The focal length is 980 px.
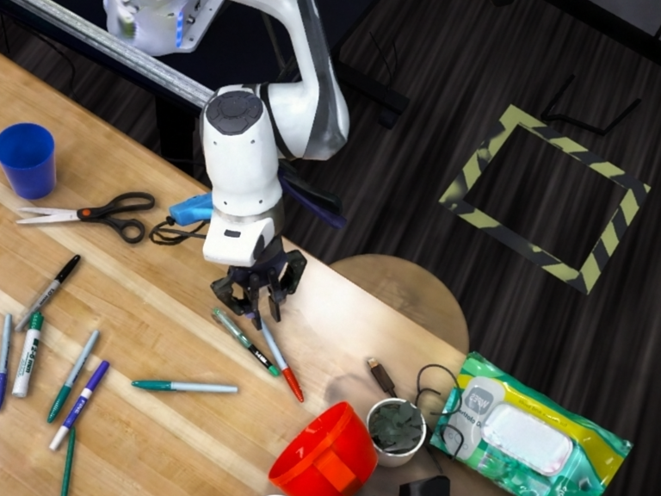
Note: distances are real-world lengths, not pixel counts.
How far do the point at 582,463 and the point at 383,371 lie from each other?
0.972ft

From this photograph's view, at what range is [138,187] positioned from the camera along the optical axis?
1.494 m

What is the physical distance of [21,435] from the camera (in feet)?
4.223

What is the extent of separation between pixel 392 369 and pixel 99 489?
0.423 m

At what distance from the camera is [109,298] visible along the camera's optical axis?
139.7cm

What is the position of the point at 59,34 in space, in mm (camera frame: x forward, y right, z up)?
(1677, -461, 365)

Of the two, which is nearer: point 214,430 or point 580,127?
point 214,430

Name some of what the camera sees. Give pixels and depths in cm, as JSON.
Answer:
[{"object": "blue cup", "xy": [36, 178], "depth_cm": 140.7}, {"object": "green packet", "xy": [520, 430], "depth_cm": 132.4}, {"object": "red container", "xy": [324, 454], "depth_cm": 116.8}]

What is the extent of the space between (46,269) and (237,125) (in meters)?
0.440

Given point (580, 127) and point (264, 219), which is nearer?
point (264, 219)

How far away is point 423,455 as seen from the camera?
1332 mm

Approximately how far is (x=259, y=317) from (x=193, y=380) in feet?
0.408

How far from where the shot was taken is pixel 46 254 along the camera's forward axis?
1.420m

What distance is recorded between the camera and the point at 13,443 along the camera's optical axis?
4.201 feet

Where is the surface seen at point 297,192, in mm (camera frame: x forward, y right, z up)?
(1685, -57, 96)

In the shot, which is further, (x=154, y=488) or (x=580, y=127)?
(x=580, y=127)

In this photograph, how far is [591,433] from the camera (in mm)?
1321

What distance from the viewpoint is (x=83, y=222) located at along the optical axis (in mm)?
1453
